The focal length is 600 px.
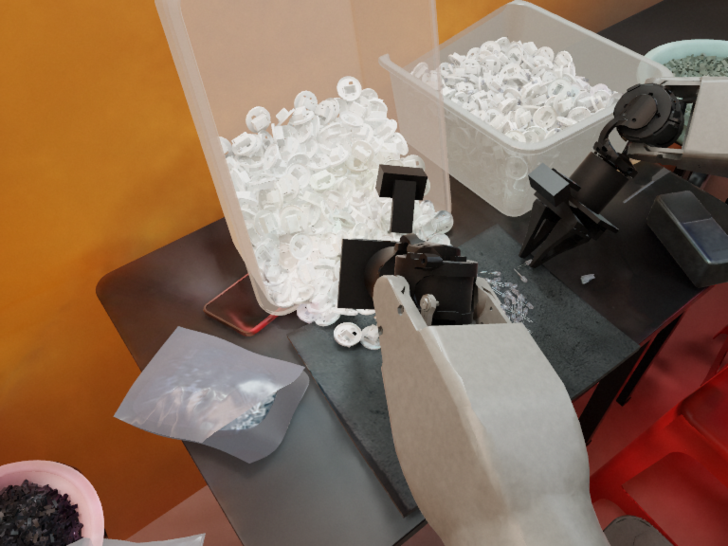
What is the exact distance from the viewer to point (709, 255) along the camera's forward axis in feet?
2.440

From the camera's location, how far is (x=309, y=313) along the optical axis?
2.454 feet

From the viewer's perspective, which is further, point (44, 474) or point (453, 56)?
point (453, 56)

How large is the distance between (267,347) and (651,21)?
1063 millimetres

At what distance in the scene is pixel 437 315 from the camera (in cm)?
41.7

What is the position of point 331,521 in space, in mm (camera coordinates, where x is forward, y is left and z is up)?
(589, 32, -245)

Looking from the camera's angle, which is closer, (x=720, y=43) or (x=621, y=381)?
(x=720, y=43)

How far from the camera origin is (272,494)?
1.993 feet

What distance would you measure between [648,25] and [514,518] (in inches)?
47.43

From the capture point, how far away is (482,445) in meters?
0.341

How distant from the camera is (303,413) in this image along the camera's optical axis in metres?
0.665

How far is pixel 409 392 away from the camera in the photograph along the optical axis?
0.396m

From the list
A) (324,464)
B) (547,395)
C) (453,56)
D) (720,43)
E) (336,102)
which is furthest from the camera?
(720,43)

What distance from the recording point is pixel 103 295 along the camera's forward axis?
78.0cm

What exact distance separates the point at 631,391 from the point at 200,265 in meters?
1.096

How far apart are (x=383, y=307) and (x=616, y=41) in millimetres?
1019

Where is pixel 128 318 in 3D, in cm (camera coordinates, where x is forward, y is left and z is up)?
(75.4, 29.7, -5.8)
